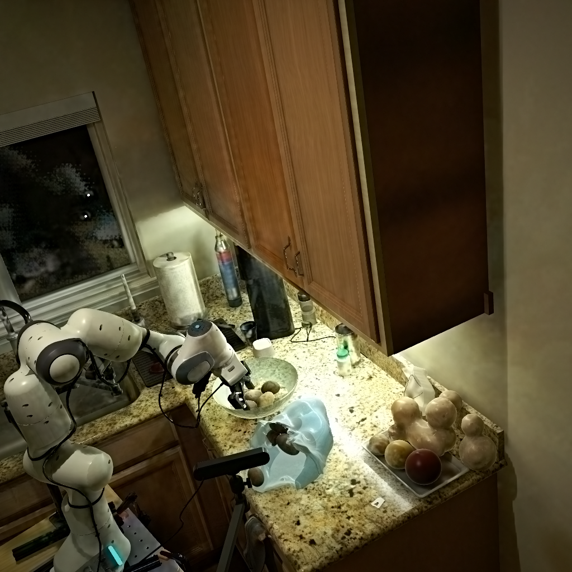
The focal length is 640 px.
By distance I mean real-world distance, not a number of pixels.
<question>Length of the straight line joining the point at (225, 563) and the point at (19, 252)? Use a full sentence.</question>
<answer>Between the point at (225, 563) and the point at (19, 252), the distance is 1.73 m.</answer>
<question>Estimate the real-world distance between the point at (567, 265) and the point at (439, 156). Use a full sentence.</question>
<answer>The vector from the point at (567, 265) to the point at (439, 156) has a length of 0.35 m.</answer>
<question>Estimate the camera's range to the point at (179, 329). Use a full sentence.</question>
<answer>The camera is separated from the point at (179, 329) by 2.77 m.</answer>
<question>Estimate depth: the point at (225, 563). Use a full sentence.</question>
<answer>The point at (225, 563) lies at roughly 1.35 m from the camera.</answer>
<question>Estimate the distance that separates the point at (382, 252) and the point at (179, 329). Use a full sentence.</question>
<answer>The distance separating the point at (382, 252) and the point at (179, 329) is roughly 1.55 m.</answer>
